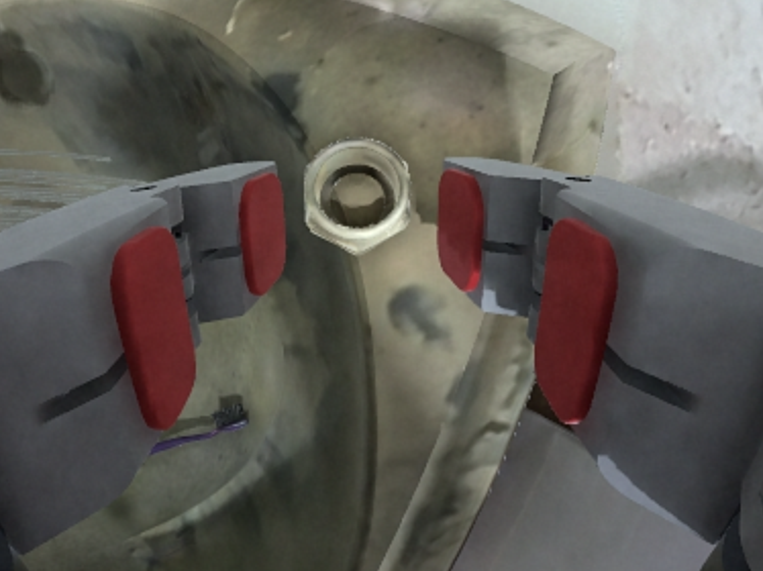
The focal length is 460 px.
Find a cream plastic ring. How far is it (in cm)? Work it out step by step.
Position in the image: (341, 158)
Endpoints: (357, 137), (357, 254)
Span in the image = 254 - 137 = 117 px
Physical span: about 4.3 cm
Depth = focal length * physical span / span in the image = 460 * 4.3 / 117 = 16.9 cm
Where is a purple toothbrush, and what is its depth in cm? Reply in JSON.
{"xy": [233, 412], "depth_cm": 37.1}
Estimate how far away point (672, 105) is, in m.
0.188
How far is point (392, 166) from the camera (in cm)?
16.3
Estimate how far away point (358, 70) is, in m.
0.189
